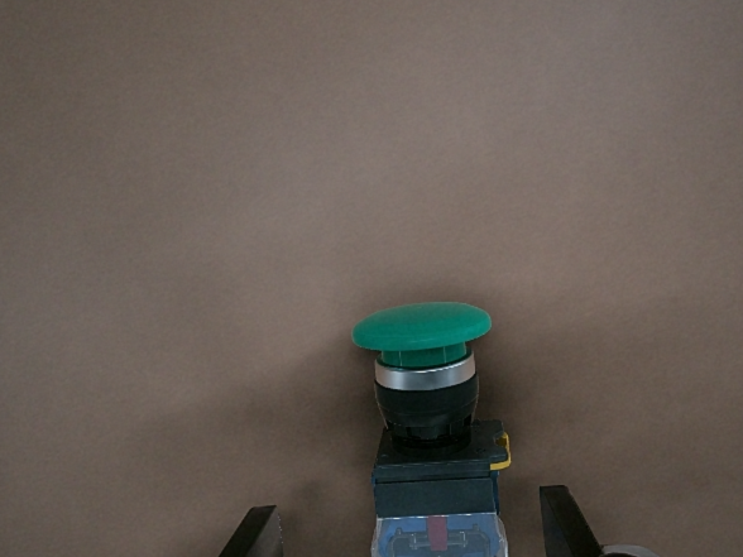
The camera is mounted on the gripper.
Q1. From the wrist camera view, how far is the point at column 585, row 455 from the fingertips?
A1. It measures 5.8 cm.

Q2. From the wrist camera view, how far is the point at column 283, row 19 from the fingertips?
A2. It measures 15.7 cm.

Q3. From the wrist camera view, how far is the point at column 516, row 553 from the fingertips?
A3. It measures 4.4 cm.

